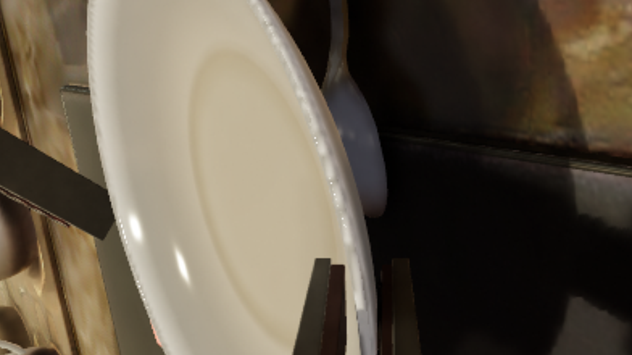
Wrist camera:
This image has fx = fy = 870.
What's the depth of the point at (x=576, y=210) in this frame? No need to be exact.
19 cm

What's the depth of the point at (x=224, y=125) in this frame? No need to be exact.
25 cm

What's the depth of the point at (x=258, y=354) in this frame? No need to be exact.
26 cm

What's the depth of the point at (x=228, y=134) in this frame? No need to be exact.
25 cm

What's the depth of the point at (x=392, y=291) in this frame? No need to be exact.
17 cm

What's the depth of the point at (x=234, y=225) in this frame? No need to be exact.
26 cm

